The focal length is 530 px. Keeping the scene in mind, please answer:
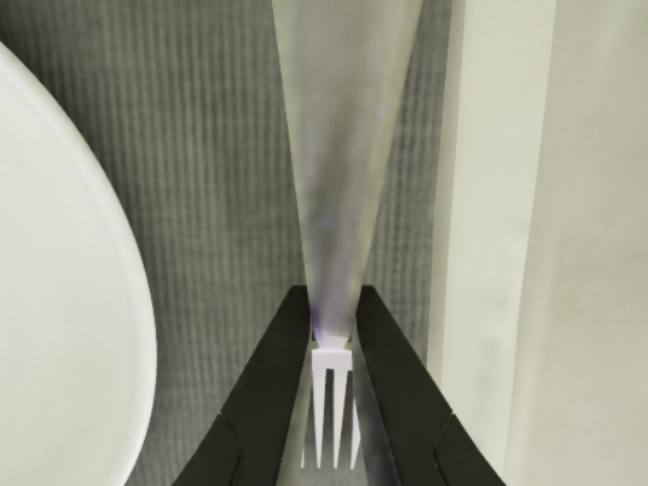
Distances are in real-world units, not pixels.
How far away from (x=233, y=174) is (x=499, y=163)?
0.250 feet

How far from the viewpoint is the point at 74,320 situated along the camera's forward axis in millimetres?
149

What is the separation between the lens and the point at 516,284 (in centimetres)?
16.4

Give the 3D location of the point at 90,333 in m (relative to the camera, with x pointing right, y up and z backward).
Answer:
(-0.066, -0.025, -0.148)

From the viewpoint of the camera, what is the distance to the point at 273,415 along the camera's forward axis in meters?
0.08

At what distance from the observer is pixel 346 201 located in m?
0.07

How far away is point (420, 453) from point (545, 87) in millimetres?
116

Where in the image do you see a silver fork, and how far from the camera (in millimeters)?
[335,76], 52 millimeters

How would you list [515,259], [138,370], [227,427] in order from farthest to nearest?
1. [515,259]
2. [138,370]
3. [227,427]

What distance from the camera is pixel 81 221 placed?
13.5cm

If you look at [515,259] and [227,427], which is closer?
[227,427]

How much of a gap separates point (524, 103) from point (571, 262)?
5.1cm

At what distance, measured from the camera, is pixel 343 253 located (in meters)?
0.08

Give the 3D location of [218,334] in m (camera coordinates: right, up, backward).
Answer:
(-0.033, -0.028, -0.164)

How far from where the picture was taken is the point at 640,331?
168mm

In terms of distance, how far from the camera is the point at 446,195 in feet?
0.51

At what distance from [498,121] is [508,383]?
8.4 cm

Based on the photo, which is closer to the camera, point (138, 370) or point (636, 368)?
point (138, 370)
